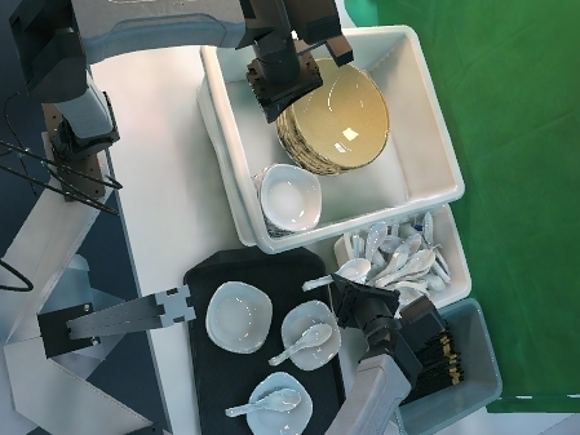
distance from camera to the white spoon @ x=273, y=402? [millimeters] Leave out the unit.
1061
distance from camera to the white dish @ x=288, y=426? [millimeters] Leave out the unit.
1065
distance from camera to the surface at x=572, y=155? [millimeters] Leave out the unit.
1030
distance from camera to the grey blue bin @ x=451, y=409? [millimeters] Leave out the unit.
1188
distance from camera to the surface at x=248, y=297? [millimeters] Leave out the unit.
1078
